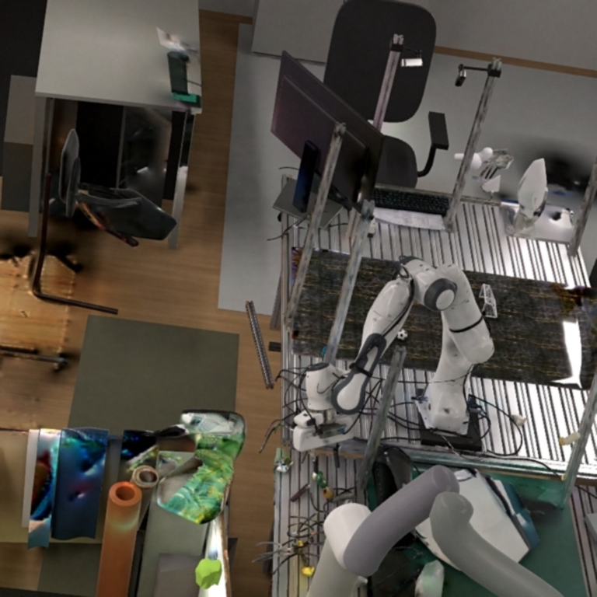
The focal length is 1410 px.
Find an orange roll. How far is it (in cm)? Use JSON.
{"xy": [121, 507], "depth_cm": 439.6}
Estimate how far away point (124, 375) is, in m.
5.681
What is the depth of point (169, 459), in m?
4.641
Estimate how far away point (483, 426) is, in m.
4.721
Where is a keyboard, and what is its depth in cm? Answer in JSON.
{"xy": [383, 197], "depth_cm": 561.0}
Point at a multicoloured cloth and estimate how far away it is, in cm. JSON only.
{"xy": [39, 521], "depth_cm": 472.9}
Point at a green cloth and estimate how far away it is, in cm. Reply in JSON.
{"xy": [212, 478], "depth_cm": 454.4}
